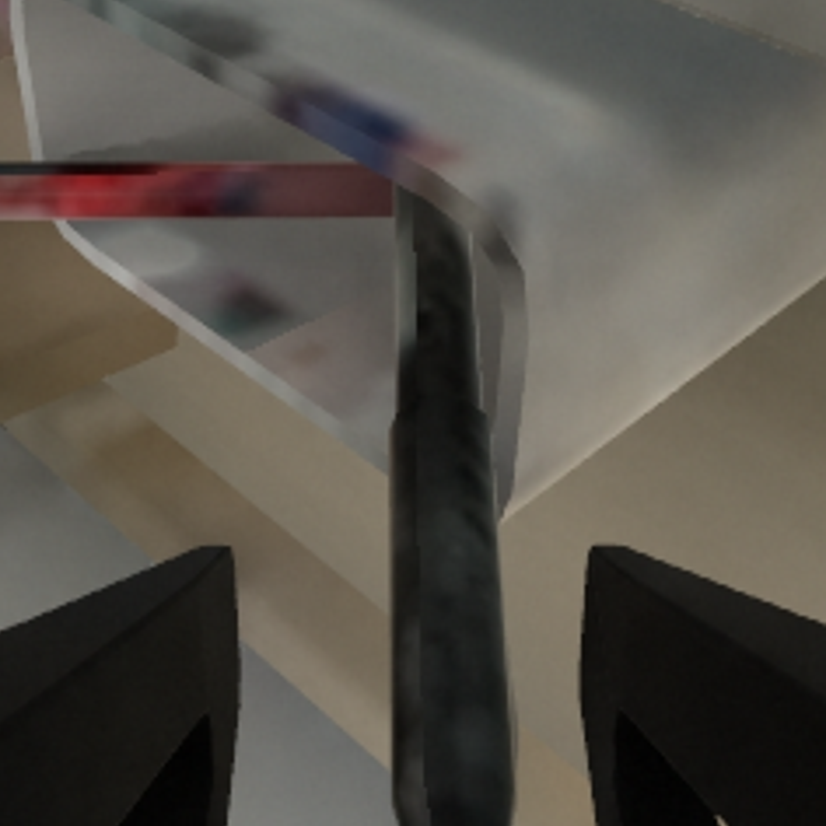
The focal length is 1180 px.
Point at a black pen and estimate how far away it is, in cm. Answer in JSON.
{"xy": [456, 467], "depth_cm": 11.3}
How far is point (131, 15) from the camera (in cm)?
12.5
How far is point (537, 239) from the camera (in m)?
0.105
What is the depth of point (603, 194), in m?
0.112
